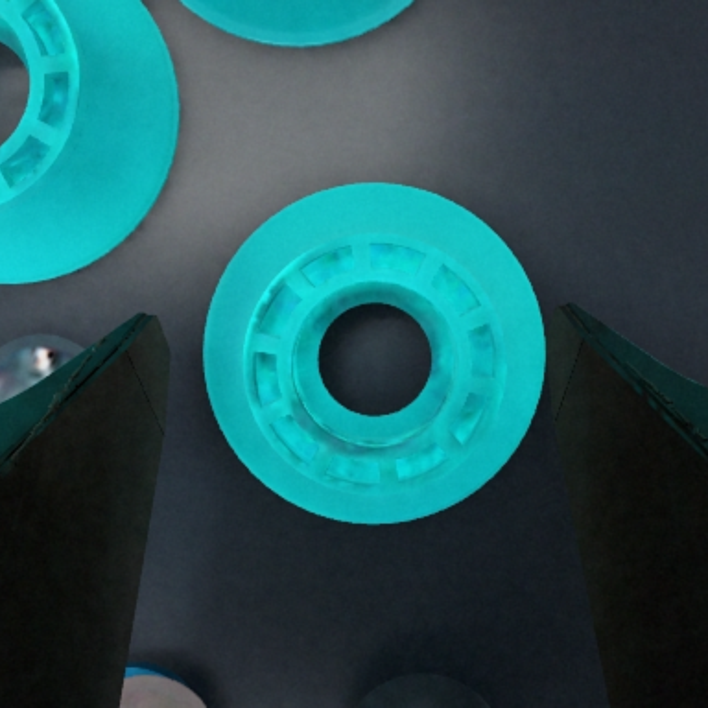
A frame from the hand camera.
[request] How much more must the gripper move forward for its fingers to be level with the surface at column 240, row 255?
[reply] 2.5 centimeters.
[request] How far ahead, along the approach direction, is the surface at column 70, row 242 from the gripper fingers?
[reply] 2.5 centimeters.
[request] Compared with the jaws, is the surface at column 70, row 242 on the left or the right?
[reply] Left.
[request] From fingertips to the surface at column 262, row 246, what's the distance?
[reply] 3.5 centimeters.
